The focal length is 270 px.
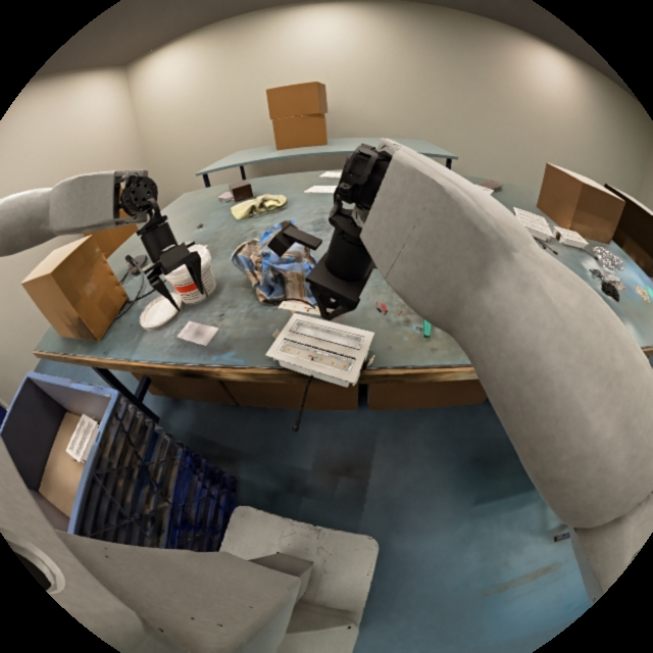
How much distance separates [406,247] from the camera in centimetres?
16.8

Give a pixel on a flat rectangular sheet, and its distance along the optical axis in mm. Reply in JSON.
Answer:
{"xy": [203, 339], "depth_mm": 512}

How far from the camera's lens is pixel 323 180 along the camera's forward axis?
1253 mm

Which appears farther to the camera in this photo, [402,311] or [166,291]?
[402,311]

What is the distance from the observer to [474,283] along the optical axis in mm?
131

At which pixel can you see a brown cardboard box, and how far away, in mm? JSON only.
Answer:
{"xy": [63, 287], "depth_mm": 411}

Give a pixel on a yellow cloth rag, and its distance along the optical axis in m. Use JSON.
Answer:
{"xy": [239, 211], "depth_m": 0.940}

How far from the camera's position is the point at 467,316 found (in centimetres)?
13.9

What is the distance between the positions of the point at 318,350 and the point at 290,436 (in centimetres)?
88.2

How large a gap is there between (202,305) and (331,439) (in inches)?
33.12

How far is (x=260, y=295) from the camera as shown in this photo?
56.1 cm

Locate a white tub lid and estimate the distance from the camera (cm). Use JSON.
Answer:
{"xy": [163, 310], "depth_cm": 58.5}

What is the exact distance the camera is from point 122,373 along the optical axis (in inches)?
57.51

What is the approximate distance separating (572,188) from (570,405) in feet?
4.28

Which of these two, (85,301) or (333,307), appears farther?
(85,301)

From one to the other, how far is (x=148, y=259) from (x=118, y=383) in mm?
605

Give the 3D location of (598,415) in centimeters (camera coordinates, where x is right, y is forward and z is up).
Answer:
(12.1, 6.9, -4.0)

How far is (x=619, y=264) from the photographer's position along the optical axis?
2.049 ft

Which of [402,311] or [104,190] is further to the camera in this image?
[402,311]

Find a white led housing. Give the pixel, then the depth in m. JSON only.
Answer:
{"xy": [322, 347], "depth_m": 0.427}

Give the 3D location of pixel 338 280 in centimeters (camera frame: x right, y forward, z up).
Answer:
(1.4, 31.3, 5.5)

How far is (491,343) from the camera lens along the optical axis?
0.404ft
